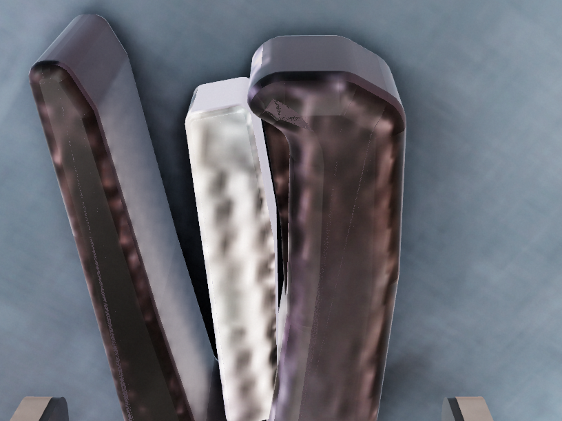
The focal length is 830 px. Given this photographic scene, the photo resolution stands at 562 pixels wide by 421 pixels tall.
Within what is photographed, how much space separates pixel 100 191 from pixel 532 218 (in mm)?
85

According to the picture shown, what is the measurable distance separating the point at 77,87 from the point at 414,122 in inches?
2.52

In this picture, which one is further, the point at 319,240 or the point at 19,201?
the point at 19,201

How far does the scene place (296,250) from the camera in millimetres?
135

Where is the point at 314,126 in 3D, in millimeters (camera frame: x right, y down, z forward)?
(5, -12, 123)

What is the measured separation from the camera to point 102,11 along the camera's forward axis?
0.476 feet

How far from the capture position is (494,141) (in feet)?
0.511

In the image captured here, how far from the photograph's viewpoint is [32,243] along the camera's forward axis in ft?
0.548

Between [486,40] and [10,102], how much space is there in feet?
0.284

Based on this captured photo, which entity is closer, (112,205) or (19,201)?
(112,205)

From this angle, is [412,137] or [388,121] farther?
[412,137]

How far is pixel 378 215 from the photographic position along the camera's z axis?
13.0 cm

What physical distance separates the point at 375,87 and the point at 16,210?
0.078m

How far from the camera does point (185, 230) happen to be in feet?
0.542

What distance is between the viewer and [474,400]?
0.491 ft

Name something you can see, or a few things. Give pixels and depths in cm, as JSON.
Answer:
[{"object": "stapler", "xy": [171, 372], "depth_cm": 14.4}]

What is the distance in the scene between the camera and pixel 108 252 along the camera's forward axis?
13.2 cm

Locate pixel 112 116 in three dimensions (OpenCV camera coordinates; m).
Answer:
(-0.026, -0.015, 0.131)
